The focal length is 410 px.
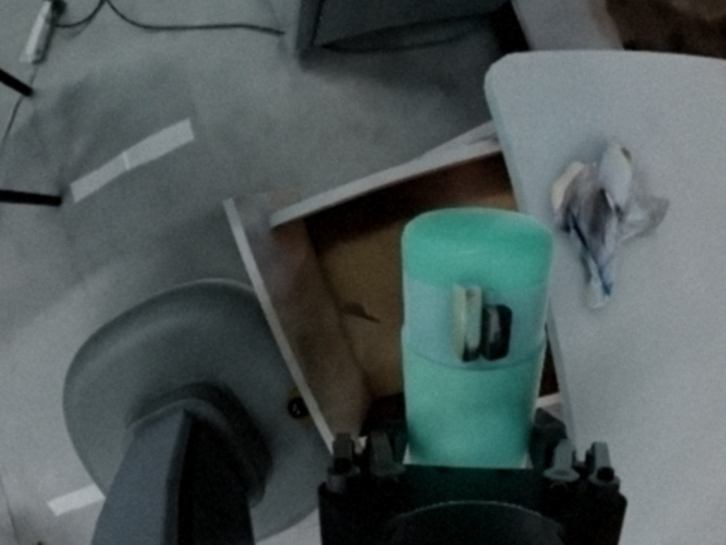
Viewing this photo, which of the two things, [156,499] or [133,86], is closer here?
[156,499]

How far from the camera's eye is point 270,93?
0.899 m

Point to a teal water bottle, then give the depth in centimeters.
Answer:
(491, 363), 14.5 centimeters

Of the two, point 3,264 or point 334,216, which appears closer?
point 334,216

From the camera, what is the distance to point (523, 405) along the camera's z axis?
0.510ft

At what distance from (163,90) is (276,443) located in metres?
0.825

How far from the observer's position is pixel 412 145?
0.972 metres

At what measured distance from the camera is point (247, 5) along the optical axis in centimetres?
86.1

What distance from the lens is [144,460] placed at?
453mm

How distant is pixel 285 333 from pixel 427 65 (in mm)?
833

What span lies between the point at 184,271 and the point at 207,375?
32.8 centimetres

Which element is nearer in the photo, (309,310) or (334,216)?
(309,310)

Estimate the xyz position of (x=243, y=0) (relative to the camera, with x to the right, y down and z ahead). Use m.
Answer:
(-0.328, -0.680, 0.857)

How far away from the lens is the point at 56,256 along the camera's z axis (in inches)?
32.83

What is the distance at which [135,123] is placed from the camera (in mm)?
846

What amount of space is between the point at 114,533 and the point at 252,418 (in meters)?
0.391

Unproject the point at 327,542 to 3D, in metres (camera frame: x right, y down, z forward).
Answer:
(-0.014, 0.077, 0.101)

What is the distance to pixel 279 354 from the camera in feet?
2.303
